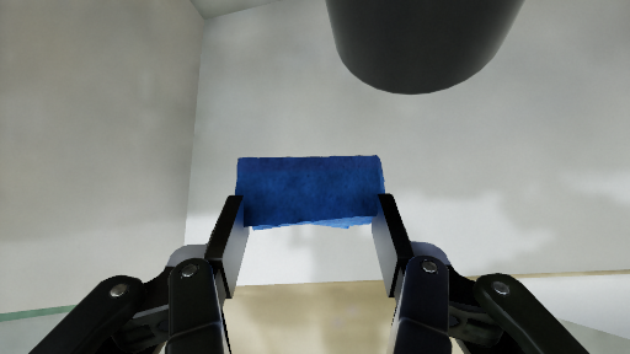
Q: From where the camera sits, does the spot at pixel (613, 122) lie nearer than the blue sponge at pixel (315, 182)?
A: no
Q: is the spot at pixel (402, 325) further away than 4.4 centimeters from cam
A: yes
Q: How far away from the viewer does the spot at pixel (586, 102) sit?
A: 42.7 centimeters
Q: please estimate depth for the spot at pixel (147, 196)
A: 44.1 centimeters
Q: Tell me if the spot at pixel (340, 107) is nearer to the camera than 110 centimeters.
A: yes
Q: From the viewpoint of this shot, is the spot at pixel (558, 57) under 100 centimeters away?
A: yes
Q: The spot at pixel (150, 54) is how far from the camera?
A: 48.4 centimeters
